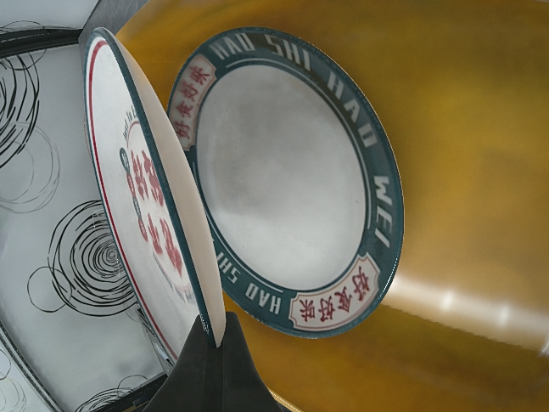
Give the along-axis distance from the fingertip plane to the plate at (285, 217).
Around 3.6 in to go.
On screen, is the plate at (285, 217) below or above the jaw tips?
The plate at (285, 217) appears above the jaw tips in the photo.
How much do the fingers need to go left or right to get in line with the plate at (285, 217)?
1.5 in right, more or less.
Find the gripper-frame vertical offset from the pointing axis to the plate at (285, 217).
The gripper should go 0.6 in down.
